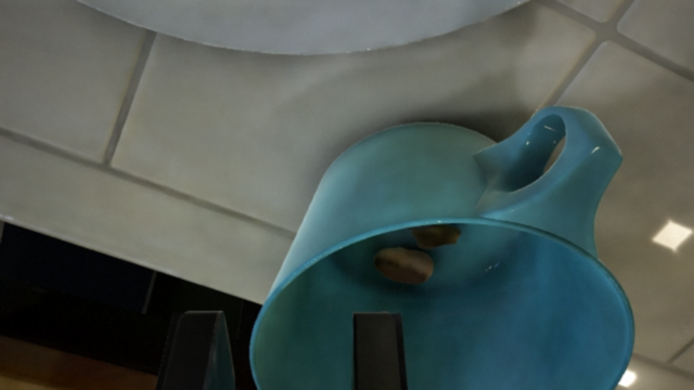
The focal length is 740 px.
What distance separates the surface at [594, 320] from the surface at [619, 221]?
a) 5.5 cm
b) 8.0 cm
a
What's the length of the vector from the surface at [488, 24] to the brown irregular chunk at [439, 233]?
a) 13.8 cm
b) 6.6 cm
b
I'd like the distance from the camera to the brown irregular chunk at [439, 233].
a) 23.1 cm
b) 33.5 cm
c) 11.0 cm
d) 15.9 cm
a
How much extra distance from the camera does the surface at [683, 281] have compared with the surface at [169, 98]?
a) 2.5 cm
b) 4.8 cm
b
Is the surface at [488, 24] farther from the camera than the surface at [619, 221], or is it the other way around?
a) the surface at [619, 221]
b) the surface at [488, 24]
a
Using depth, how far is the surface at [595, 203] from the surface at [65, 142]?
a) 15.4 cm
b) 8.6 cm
a
